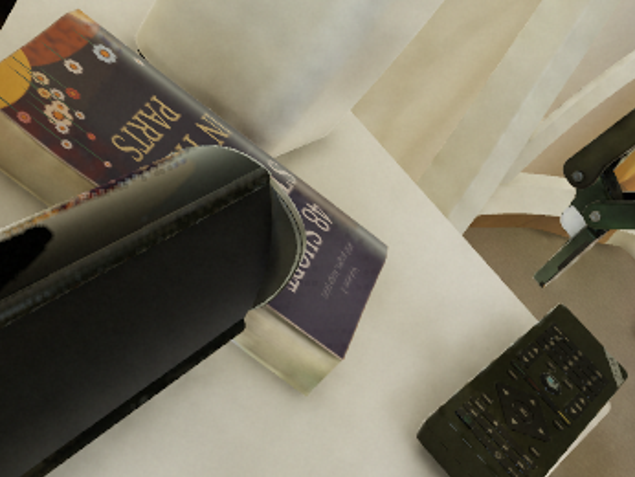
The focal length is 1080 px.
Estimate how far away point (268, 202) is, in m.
0.40
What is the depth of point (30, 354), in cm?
29.9
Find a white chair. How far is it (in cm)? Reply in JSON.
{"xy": [540, 65], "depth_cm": 81.6}
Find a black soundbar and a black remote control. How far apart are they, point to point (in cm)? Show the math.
Black soundbar: pixel (74, 318), depth ≈ 31.3 cm
Black remote control: pixel (487, 455), depth ≈ 47.3 cm
Gap across the image ≈ 16.5 cm
Depth gap = 47.3 - 31.3 = 16.0 cm
Distance = √(gap across the image² + depth gap²) = √(16.5² + 16.0²) = 23.0 cm
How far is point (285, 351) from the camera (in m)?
0.46
